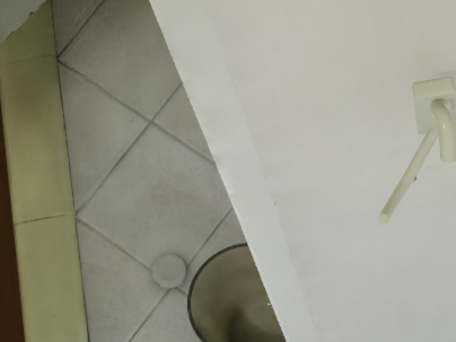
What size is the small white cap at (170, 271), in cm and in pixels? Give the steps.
Real size ≈ 3.0 cm
Edge pixels: (152, 271), (187, 271)
Size in pixels = 187 - 152 = 35 px
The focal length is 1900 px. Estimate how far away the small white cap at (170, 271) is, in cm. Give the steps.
Depth = focal length × real size / size in pixels = 1900 × 3.0 / 35 = 162.9 cm
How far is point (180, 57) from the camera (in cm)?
74.7
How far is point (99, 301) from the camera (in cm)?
164.4
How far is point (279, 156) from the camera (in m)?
0.86
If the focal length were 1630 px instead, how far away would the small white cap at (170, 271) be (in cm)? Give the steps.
Depth = focal length × real size / size in pixels = 1630 × 3.0 / 35 = 139.7 cm
